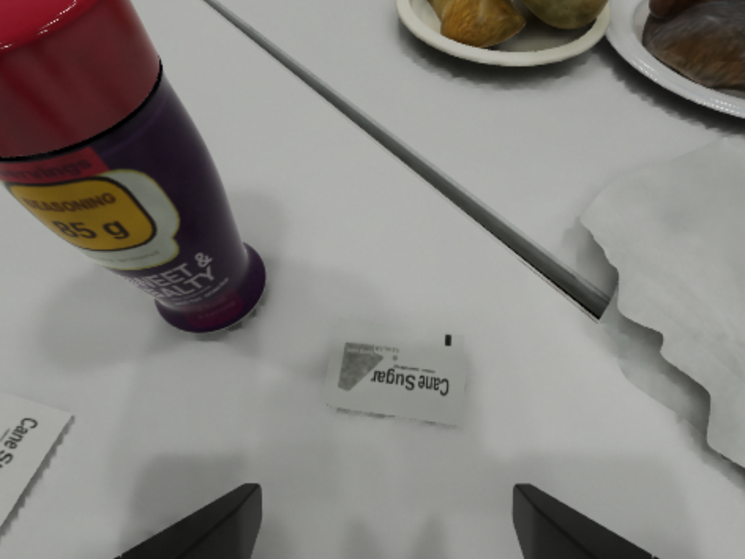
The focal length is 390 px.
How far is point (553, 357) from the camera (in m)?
0.165
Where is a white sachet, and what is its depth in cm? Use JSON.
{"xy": [359, 379], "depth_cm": 15.7}
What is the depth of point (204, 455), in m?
0.146
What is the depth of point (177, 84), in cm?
25.0
